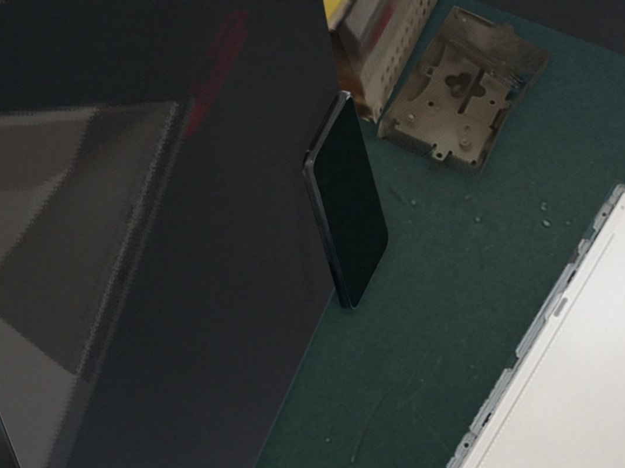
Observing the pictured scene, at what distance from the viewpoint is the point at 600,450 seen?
1733mm

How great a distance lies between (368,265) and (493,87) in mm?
191

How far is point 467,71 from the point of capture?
75.92 inches

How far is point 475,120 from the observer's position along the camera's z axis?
1.904m

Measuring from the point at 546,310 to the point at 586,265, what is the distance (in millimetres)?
46

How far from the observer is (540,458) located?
171.3 cm

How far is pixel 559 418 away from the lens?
173.1cm

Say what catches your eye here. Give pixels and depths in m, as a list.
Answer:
- black smartphone [349, 253]: 1.789 m
- metal power supply [448, 92]: 1.915 m

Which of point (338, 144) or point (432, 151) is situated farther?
point (432, 151)

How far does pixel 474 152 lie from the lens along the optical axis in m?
1.887

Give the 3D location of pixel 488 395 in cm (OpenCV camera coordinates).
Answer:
(11.9, 10.9, 173.1)

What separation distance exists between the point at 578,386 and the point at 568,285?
8.0 cm

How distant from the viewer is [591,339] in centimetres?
176.7

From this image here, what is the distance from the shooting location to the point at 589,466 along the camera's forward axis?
172.4cm

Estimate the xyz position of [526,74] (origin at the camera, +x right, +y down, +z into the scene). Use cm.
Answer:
(16.1, -12.1, 193.4)

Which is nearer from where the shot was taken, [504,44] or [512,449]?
[512,449]

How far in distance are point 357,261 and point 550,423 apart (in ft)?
0.607
